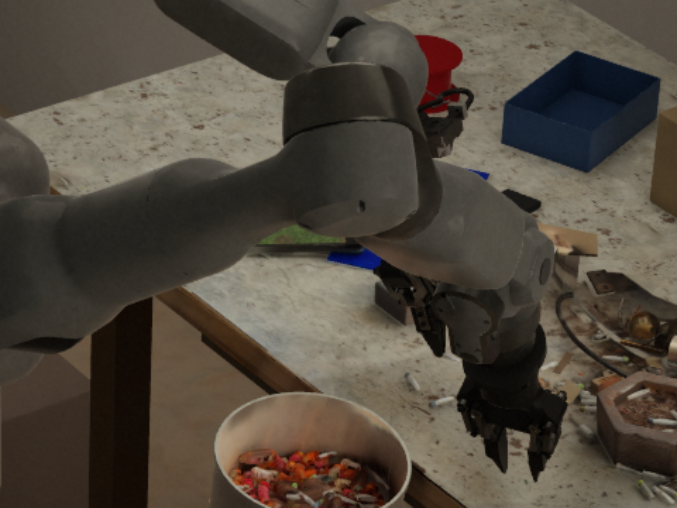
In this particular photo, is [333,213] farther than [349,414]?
No

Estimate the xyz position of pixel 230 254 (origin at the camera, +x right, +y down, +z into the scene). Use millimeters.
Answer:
(-78, 1, 2470)

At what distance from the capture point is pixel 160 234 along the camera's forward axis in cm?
247.2

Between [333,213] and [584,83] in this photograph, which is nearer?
[333,213]

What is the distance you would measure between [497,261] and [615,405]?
676 mm

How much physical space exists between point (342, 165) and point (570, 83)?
1.530m

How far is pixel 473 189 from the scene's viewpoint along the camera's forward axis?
2530 mm

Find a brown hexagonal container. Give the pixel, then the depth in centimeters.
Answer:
(639, 448), 320.8 centimeters

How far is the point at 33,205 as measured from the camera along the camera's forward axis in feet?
8.387

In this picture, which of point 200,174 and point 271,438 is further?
point 271,438

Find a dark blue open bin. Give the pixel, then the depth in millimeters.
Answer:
[601,98], 3857 millimeters

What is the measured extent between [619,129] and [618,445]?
24.51 inches

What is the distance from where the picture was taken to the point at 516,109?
3727 millimetres

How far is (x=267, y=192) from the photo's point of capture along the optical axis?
2.401 m

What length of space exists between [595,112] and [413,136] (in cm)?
142.2

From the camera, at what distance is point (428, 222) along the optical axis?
2.493m

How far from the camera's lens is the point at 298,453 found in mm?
3278

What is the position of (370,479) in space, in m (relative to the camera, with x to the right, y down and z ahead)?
(0.030, 0.216, 3.269)

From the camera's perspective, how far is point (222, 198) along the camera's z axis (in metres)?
2.428
